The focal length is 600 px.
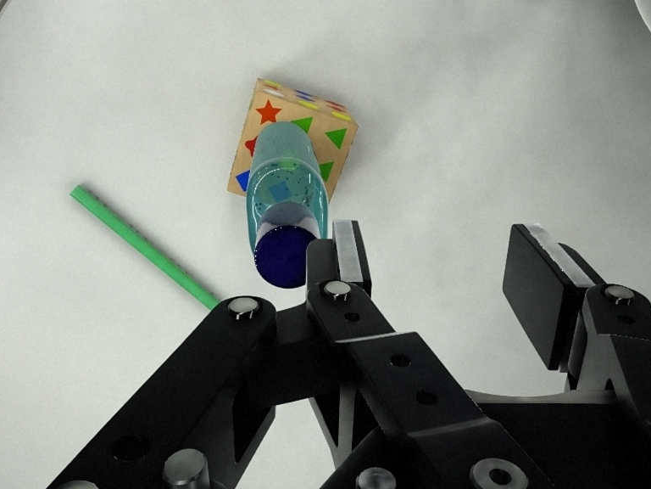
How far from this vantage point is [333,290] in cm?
11.7

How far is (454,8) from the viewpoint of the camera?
333 millimetres

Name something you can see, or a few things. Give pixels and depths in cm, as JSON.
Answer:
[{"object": "teal bottle", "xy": [278, 158], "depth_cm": 22.0}, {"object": "green stick", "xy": [125, 228], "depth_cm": 36.0}]

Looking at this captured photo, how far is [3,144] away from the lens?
343mm

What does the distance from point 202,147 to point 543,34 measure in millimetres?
205

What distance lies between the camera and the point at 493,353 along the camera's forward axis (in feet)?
1.375

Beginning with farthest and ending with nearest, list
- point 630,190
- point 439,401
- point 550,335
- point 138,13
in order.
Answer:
point 630,190, point 138,13, point 550,335, point 439,401

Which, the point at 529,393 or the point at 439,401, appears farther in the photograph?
the point at 529,393

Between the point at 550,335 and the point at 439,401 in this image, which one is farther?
the point at 550,335

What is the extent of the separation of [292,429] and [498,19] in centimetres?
29.9

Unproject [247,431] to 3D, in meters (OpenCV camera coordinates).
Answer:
(-0.015, 0.035, 0.113)

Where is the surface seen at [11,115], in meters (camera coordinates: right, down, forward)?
(-0.177, -0.073, 0.337)

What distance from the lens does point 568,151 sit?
14.48 inches

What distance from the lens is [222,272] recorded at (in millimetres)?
382

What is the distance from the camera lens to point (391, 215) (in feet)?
1.232

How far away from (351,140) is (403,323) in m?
0.153

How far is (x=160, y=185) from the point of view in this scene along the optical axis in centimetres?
35.8

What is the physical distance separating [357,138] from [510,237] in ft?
0.667
